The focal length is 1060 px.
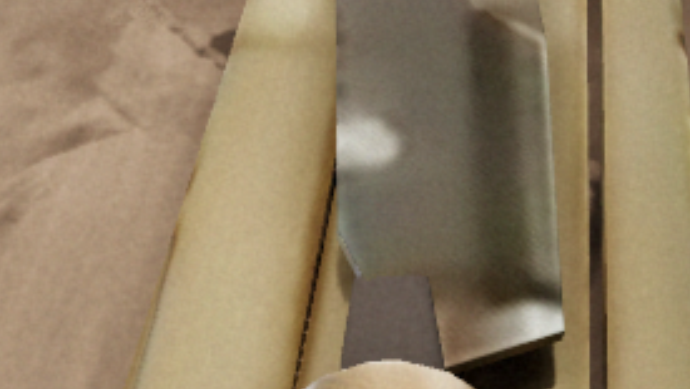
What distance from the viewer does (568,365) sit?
0.651 ft

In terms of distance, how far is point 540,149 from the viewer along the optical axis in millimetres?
221

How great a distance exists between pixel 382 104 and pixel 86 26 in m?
0.092

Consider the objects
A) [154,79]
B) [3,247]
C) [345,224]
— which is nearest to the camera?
[345,224]

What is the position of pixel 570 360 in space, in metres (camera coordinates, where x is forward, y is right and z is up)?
(0.199, 0.043, -0.031)

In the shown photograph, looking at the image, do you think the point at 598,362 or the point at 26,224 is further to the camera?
the point at 26,224

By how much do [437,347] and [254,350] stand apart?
0.038 m

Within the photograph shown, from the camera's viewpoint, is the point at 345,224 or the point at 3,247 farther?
the point at 3,247

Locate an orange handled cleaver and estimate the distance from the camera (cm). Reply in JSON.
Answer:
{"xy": [447, 202], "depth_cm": 21.0}

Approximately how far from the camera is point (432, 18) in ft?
0.826

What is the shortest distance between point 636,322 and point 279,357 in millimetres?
69

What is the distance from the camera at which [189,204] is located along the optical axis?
22.5 centimetres

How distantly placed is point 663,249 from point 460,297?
51 mm

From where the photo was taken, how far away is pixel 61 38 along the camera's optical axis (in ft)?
0.904

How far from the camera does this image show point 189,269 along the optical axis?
8.37 inches

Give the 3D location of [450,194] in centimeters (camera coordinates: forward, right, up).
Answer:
(21.1, 2.1, 0.0)

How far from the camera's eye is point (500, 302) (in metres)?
0.192

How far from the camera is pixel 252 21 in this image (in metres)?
0.264
